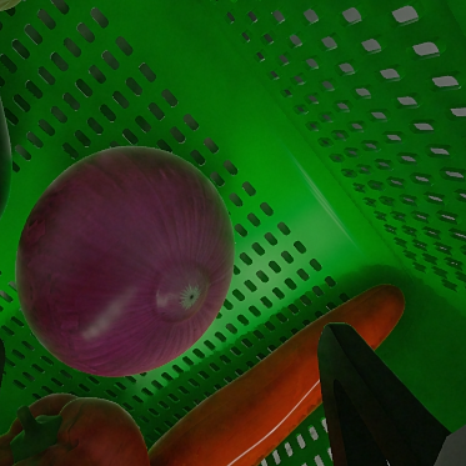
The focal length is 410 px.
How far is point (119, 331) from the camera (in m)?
0.112
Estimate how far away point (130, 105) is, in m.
0.148
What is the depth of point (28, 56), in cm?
14.5
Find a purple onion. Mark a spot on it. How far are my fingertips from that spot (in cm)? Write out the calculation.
Where the fingertips would meet: at (158, 342), depth: about 11.3 cm
Purple onion: at (140, 281), depth: about 10.9 cm
Ahead = object depth - fingertip depth = 10.9 - 11.3 = -0.4 cm
Right of the fingertips: about -0.5 cm
Down from the fingertips: about -1.7 cm
Total distance = sqrt(ahead^2 + right^2 + down^2) = sqrt((-0.4)^2 + (-0.5)^2 + (-1.7)^2) = 1.8 cm
